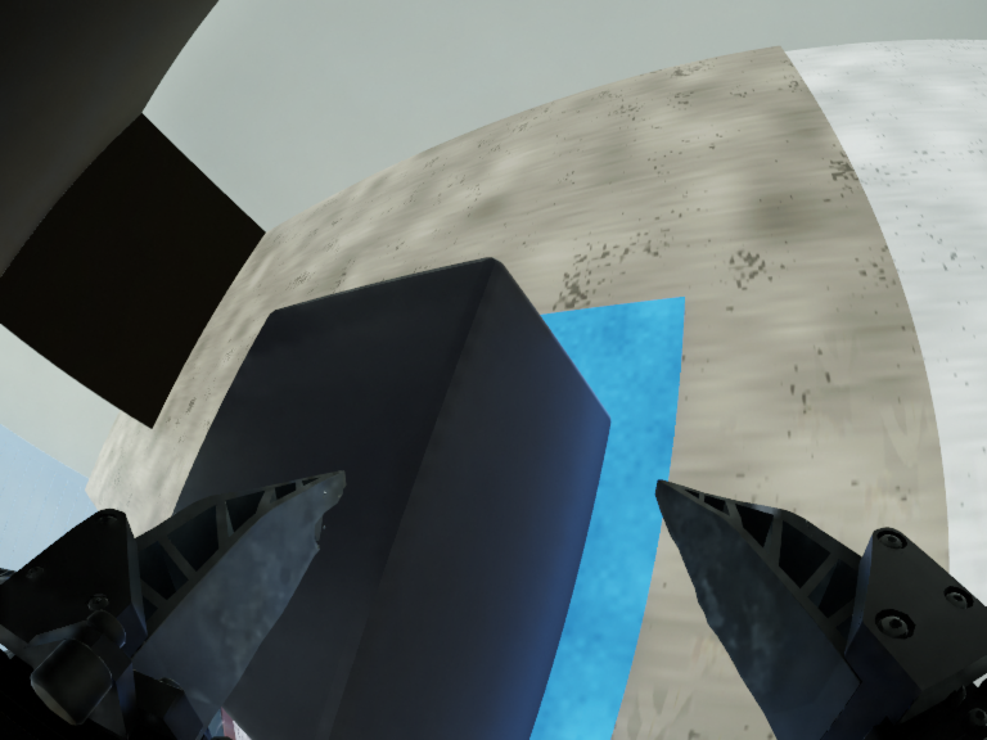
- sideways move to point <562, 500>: right: 2.6cm
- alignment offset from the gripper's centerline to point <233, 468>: left: 12.1cm / down: 3.0cm
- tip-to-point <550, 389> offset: right: 1.9cm / up: 0.3cm / forward: 8.0cm
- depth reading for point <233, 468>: 18.5cm
